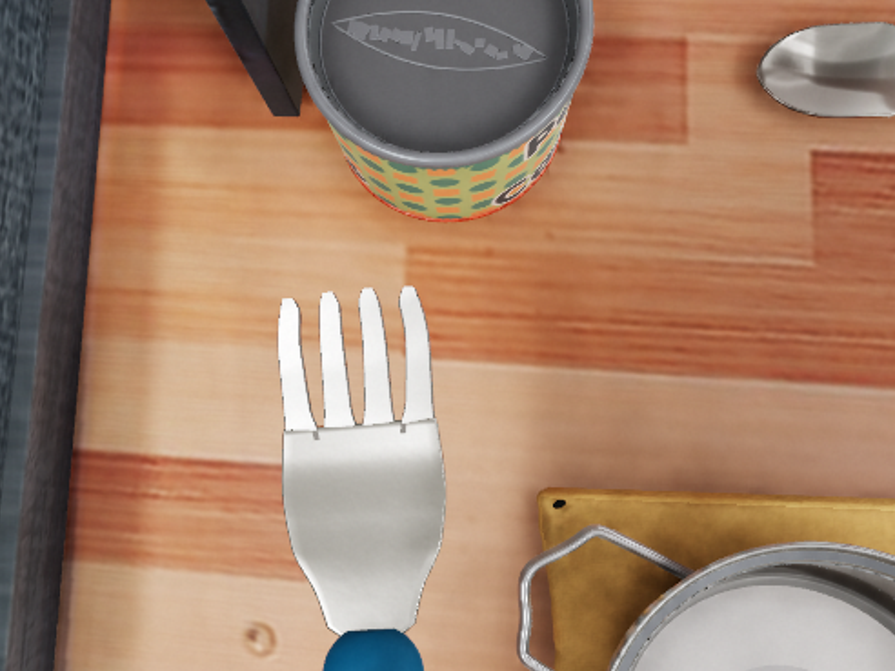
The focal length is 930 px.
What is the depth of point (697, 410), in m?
0.249
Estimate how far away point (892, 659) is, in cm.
22.5
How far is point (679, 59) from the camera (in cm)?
26.5
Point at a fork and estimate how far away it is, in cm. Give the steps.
Location: (390, 466)
Endpoints: (300, 568), (434, 564)
Apparent size = √((434 − 300)² + (568 − 564)²) = 134 px
Real size ≈ 2.2 cm
Distance = focal length × real size ÷ apparent size = 930 × 2.2 ÷ 134 = 15.3 cm
